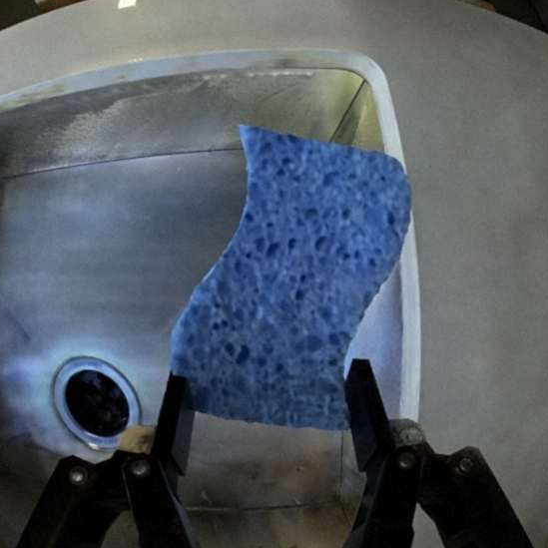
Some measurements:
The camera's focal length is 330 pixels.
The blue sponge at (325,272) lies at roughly 11.3 centimeters from the camera.
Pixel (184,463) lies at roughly 9.4 centimeters from the camera.
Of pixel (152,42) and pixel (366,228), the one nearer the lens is pixel (366,228).
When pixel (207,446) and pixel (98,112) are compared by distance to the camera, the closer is pixel (98,112).
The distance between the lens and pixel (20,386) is 31.3 centimeters.
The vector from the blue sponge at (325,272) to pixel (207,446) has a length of 30.5 centimeters.
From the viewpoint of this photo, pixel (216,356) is 10.8 centimeters away.
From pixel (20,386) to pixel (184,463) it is 37.5 centimeters.
